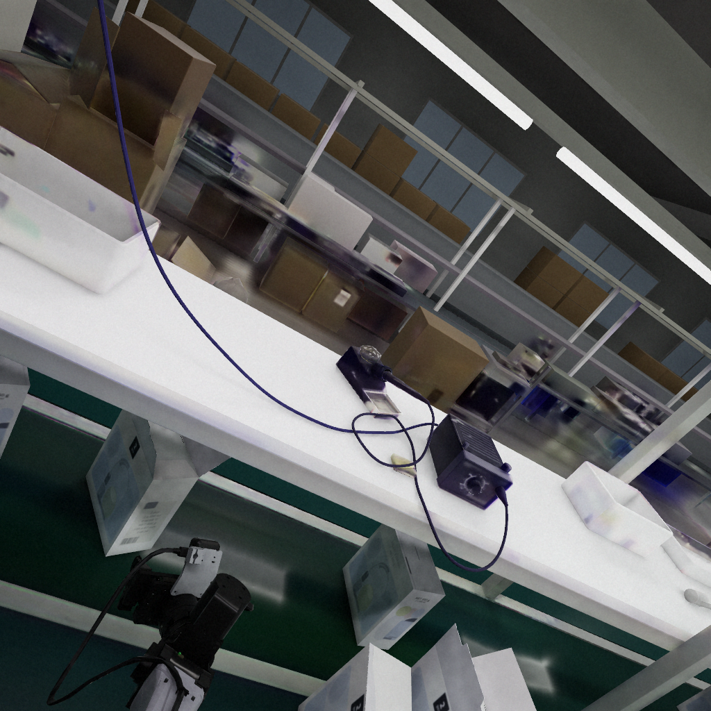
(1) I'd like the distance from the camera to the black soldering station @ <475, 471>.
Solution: Measured from the camera, the black soldering station @ <475, 471> is 830mm away.
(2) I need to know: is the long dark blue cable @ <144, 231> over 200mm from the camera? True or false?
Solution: True
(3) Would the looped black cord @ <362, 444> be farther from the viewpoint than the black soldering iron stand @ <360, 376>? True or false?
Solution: False
